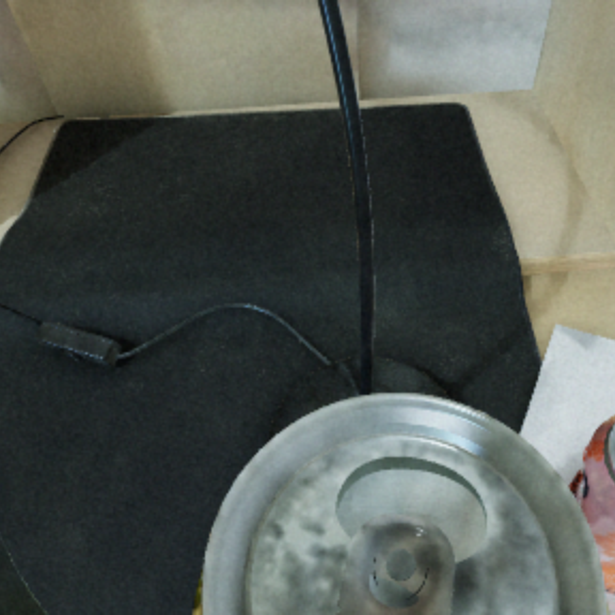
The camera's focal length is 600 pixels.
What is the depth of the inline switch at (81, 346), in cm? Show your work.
Real size ≈ 5.8 cm
Edge pixels: (36, 333), (115, 356)
Size in pixels = √((115 − 36)² + (356 − 333)²) = 82 px
Depth = focal length × real size ÷ size in pixels = 600 × 5.8 ÷ 82 = 42.4 cm
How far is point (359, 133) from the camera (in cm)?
21.0
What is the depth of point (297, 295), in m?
0.454
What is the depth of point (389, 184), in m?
0.526
